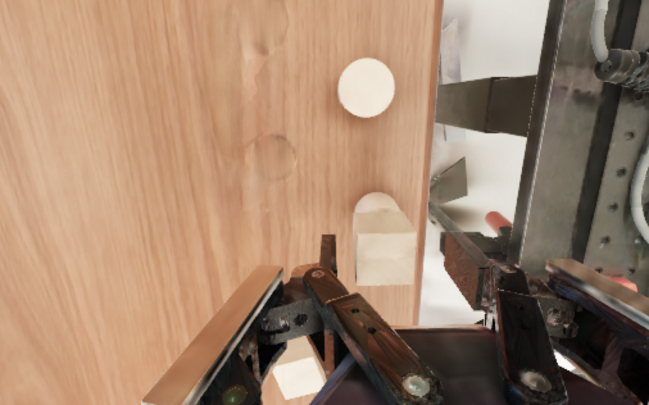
- Who is nearer to the camera, the spot at (331, 369) or the spot at (177, 230)?
- The spot at (331, 369) sits closer.
- Who is nearer to the camera, the spot at (222, 145) or the spot at (353, 317)?
- The spot at (353, 317) sits closer.
- What's the range from the camera to the spot at (332, 171) (mm)?
- I'd estimate 202 millimeters.
